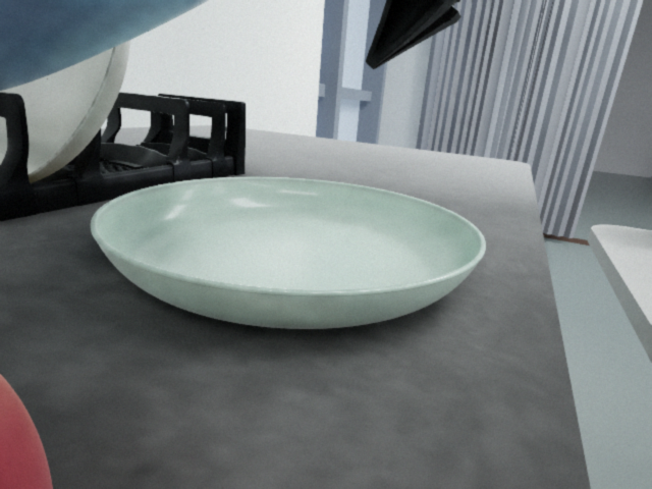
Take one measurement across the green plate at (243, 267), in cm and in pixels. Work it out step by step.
True size ≈ 16.9 cm
Opposite edges: (103, 253), (484, 253)
Size in the image = 484 - 103 = 381 px
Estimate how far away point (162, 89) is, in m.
0.925
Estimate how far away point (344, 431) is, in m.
0.115
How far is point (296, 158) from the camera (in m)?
0.623
